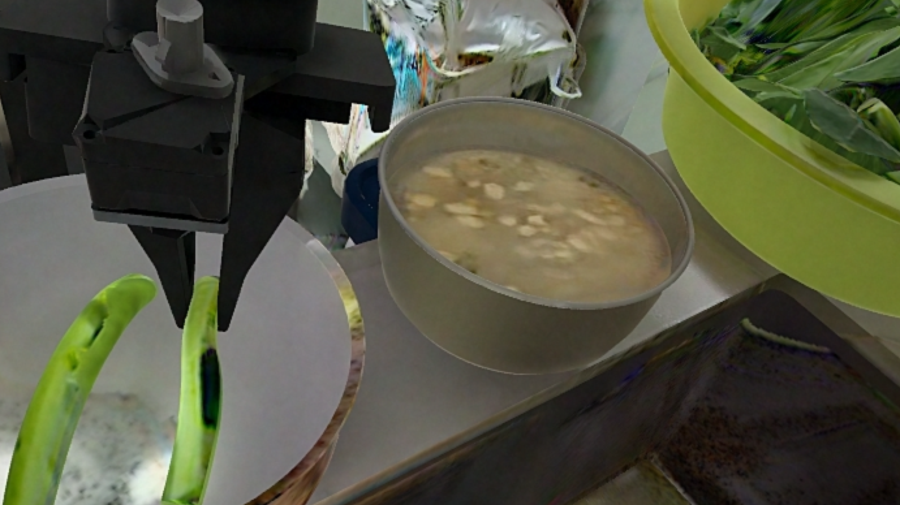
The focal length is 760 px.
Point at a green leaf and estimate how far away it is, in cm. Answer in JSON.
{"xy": [831, 115], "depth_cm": 34.7}
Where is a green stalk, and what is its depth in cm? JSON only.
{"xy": [207, 411], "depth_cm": 22.4}
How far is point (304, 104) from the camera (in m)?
0.248
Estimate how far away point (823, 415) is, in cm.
47.3
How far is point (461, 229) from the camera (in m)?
0.340
